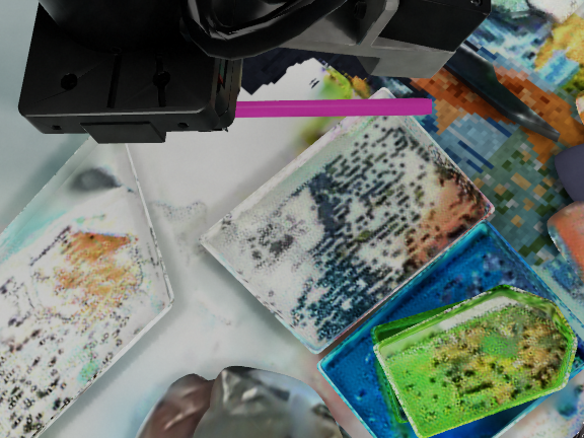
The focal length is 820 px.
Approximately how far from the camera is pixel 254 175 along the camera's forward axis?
41.9cm

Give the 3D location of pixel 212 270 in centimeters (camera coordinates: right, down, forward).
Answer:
(-4.0, 2.5, 40.5)

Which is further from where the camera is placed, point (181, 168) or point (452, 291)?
point (181, 168)

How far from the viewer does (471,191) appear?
1.305 ft

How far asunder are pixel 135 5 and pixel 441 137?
8.56 inches

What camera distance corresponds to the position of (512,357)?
1.186ft

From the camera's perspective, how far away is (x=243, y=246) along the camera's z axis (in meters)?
0.404

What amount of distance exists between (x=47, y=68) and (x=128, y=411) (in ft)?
0.619

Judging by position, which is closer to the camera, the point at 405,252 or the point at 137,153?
the point at 405,252

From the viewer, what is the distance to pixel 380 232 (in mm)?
400

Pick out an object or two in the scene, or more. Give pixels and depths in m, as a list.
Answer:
- green tray (445, 383): 0.361 m
- white tray (329, 219): 0.405 m

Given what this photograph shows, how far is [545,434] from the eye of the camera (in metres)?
0.366

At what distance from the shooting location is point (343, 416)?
1.236 feet

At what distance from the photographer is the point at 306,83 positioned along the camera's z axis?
433 millimetres

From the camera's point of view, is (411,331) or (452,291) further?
(452,291)

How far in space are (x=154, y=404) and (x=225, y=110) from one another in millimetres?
175

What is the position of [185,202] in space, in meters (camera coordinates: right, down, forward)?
(-0.055, -0.009, 0.419)

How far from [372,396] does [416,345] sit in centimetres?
3.2
